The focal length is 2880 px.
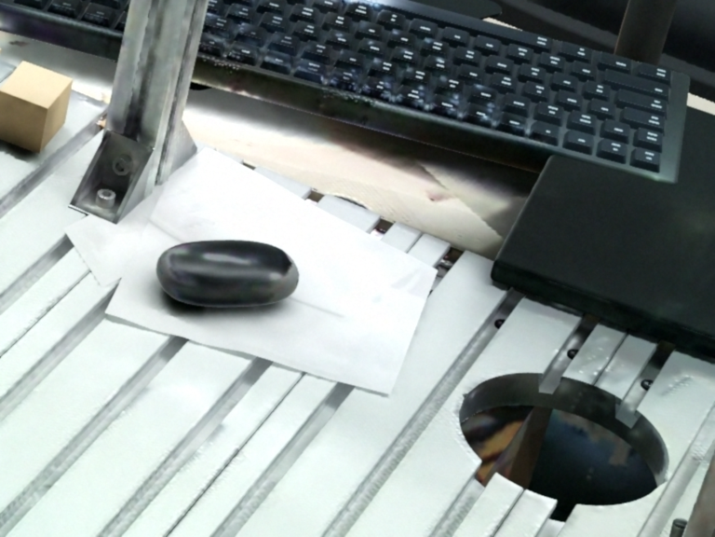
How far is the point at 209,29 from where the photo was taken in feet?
5.219

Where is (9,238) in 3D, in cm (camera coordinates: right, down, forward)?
(-17.0, -1.5, 140.8)

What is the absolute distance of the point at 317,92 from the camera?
1568mm

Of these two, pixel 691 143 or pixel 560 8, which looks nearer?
pixel 691 143

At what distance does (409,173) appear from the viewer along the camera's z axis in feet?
5.155

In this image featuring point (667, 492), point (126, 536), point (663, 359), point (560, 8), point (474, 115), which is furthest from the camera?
point (560, 8)

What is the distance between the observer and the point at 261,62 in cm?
157.5

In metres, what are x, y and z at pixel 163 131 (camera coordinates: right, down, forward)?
(-0.098, -0.069, 1.447)

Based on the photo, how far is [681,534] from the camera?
1158 millimetres

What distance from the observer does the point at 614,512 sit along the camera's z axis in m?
1.326

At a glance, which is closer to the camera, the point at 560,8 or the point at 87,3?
the point at 87,3

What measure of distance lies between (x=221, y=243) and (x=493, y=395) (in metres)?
0.152

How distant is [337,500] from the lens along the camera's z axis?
1.288 m

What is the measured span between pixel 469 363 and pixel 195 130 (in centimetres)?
23.1

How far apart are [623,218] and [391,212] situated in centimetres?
12.3

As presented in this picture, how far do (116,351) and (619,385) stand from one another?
25.2cm

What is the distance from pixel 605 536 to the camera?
1309 mm

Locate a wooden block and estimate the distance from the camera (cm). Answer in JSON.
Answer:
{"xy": [41, 107], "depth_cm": 146.4}
